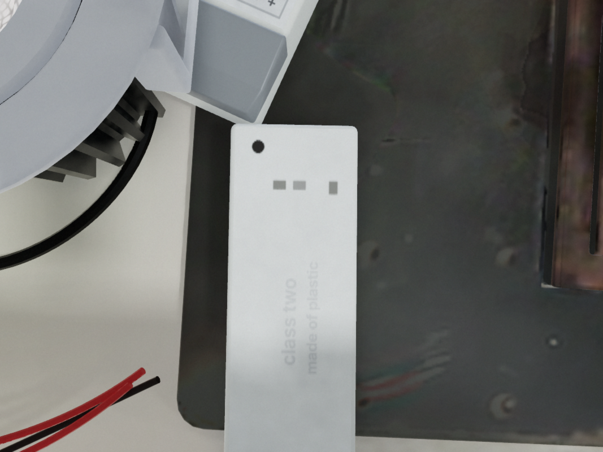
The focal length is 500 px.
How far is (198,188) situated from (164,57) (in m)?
0.054

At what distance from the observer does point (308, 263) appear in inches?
4.49

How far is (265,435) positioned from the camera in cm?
11.2

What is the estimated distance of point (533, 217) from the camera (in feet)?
0.459

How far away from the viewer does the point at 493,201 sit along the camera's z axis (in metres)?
0.140

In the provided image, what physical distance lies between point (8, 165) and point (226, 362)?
6.1 centimetres

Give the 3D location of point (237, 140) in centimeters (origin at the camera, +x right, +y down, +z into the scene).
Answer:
(-1.5, -2.0, 11.5)

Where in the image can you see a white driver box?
(298, 261)

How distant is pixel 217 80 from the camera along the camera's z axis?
0.117m

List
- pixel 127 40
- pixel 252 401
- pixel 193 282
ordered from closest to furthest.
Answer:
pixel 127 40
pixel 252 401
pixel 193 282

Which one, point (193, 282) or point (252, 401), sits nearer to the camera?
point (252, 401)

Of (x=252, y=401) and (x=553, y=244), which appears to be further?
(x=553, y=244)

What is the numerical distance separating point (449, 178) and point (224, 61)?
69 mm

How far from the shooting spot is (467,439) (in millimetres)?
136

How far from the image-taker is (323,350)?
0.113 meters

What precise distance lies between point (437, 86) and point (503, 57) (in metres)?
0.021

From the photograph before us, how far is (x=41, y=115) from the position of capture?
0.254 feet

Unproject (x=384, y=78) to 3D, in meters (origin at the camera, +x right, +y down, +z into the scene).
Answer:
(0.023, -0.042, 0.140)
